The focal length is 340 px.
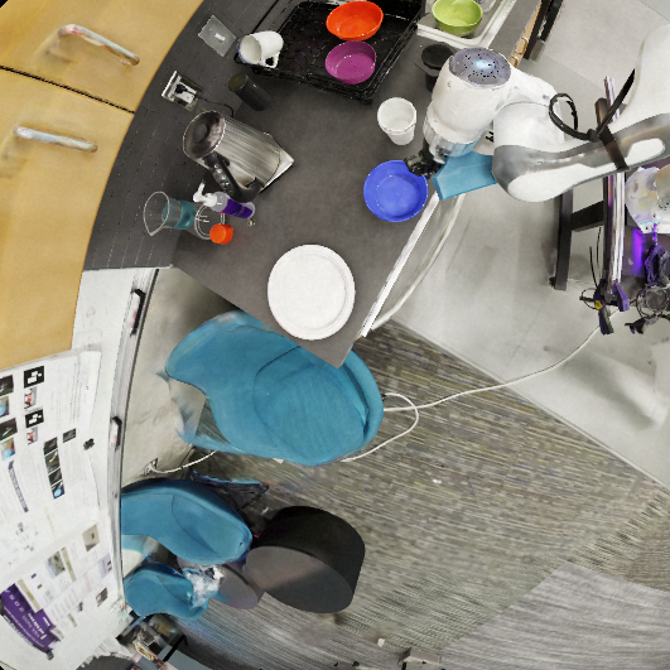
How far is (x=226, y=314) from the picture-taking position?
97.2 cm

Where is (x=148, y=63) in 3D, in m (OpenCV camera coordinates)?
(-0.231, -0.321, 0.266)

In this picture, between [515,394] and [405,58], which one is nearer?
[405,58]

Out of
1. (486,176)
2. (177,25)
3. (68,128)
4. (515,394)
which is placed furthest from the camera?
(515,394)

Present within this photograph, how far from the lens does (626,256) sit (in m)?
0.628

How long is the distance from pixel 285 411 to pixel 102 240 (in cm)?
99.9

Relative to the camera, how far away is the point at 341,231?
2.496ft

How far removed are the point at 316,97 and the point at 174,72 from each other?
14.28 inches

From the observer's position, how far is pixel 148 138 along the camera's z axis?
59.7 centimetres

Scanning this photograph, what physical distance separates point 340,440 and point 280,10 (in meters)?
1.530

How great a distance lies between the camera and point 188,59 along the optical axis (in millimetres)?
535

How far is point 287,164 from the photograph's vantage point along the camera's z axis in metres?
0.755

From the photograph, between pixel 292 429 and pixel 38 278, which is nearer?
pixel 38 278

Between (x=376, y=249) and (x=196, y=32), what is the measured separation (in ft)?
2.246

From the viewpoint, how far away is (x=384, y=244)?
29.04 inches

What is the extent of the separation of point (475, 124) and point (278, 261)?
0.566 m

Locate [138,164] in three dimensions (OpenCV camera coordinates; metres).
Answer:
(-0.463, -0.391, 0.619)

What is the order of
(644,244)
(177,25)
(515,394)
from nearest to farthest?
(177,25) < (644,244) < (515,394)

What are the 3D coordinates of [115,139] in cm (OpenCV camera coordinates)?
(-27.2, -23.5, 30.1)

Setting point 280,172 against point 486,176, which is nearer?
point 486,176

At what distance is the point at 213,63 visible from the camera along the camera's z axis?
600 millimetres

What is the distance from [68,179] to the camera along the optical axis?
10.79 inches

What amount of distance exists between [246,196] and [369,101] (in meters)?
0.356
